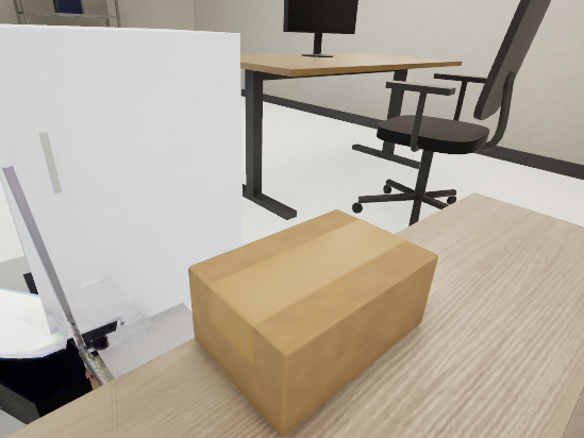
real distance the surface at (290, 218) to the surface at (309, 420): 68 inches.
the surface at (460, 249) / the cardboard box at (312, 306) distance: 10 inches.
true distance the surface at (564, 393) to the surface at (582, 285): 6 inches.
